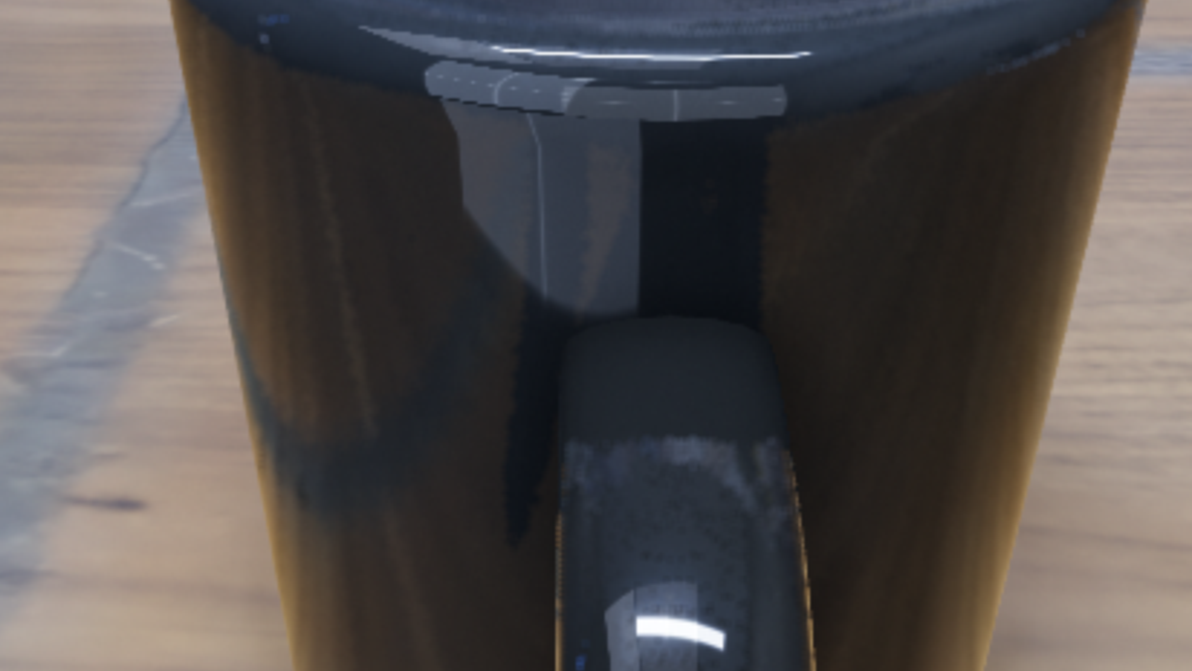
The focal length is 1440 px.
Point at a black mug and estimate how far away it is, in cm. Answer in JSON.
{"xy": [742, 351], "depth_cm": 10.9}
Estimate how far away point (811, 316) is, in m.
0.11
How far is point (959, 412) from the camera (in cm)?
12.7
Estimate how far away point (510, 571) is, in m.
0.13
